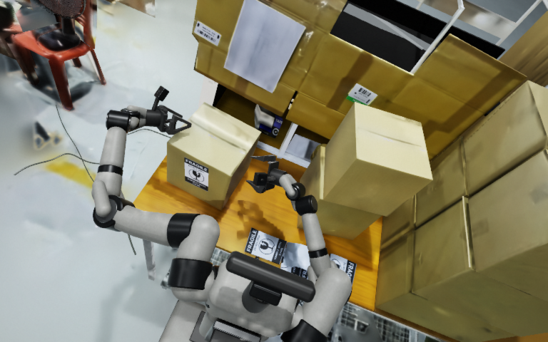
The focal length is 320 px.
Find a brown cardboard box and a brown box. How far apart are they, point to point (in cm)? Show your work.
Brown cardboard box: pixel (354, 175), depth ≈ 101.1 cm
Brown box: pixel (198, 169), depth ≈ 114.9 cm
Offset in the image plane ≈ 52.4 cm
Depth offset = 114.9 - 101.1 = 13.8 cm
Distance = √(offset in the image plane² + depth offset²) = √(52.4² + 13.8²) = 54.2 cm
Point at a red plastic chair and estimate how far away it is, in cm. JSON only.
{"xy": [15, 43], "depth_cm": 218.2}
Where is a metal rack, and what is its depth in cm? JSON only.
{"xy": [482, 19], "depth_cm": 125.9}
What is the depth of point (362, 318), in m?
2.019
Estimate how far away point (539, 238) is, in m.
0.689
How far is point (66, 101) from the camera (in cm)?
236.0
